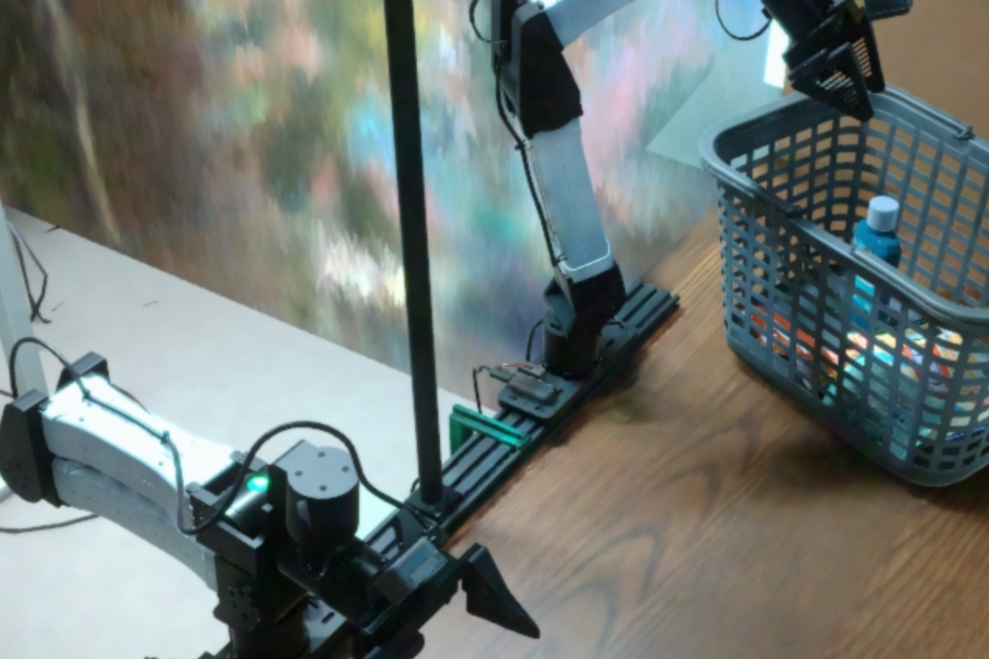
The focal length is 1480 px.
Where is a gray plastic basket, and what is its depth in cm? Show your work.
Pixel: (818, 310)
Edge pixels: (800, 405), (964, 123)
Span in the image = sqrt((964 - 800)^2 + (405 - 123)^2) = 326 px
Physical span: about 36.9 cm
Distance = focal length * physical span / span in the image = 1480 * 36.9 / 326 = 167.5 cm
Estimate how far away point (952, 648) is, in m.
1.419
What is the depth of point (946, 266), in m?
1.738
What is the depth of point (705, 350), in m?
1.768
